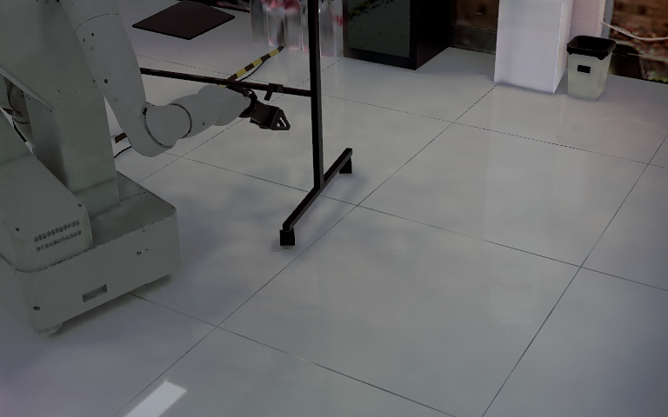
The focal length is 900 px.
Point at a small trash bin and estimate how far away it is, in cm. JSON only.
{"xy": [583, 63], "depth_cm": 383.2}
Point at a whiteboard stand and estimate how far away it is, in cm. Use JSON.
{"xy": [321, 183], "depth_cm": 307.0}
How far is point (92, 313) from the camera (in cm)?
262.9
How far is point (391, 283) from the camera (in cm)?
272.3
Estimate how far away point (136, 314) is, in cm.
262.0
